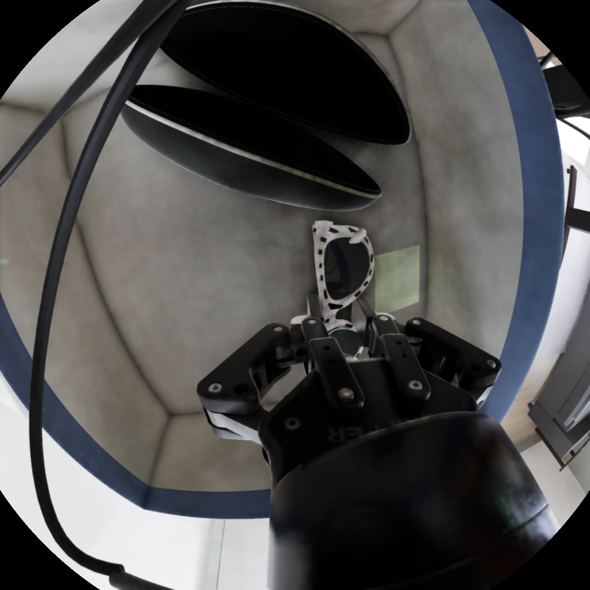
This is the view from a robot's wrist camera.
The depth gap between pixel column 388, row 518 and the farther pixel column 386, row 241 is 140 millimetres.
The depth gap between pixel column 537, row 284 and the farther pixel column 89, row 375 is 47 millimetres.
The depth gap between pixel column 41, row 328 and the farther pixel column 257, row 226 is 111 millimetres.
